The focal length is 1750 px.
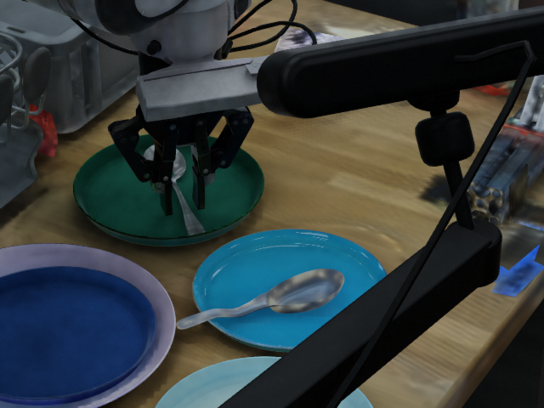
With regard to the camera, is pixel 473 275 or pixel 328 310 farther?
pixel 328 310

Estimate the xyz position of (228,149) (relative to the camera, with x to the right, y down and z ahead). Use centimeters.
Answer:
(-4.1, -5.1, 163.5)

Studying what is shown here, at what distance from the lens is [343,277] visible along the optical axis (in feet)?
5.11

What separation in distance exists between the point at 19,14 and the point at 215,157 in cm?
47.4

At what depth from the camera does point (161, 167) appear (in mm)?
1624

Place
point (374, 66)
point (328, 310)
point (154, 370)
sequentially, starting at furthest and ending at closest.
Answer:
point (328, 310), point (154, 370), point (374, 66)

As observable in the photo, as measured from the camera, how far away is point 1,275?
5.224 feet

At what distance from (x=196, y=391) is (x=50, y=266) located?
0.21 m

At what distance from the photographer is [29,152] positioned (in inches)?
68.49

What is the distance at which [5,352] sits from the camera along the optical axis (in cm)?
150.5

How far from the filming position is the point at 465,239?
838 mm

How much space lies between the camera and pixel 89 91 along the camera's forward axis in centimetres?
181.9

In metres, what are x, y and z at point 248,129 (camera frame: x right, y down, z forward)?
(-0.022, -0.069, 1.631)

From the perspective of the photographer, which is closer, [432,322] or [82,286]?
[432,322]

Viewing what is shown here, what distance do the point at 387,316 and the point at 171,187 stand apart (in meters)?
0.91

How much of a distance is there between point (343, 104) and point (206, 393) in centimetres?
69.3

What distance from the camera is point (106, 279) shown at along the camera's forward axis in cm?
157.2

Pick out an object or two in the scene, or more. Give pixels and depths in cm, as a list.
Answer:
- silver serving spoon (286, 292): 156.7 cm
- dish rack (25, 137): 176.1 cm
- blue plate (48, 325): 153.6 cm
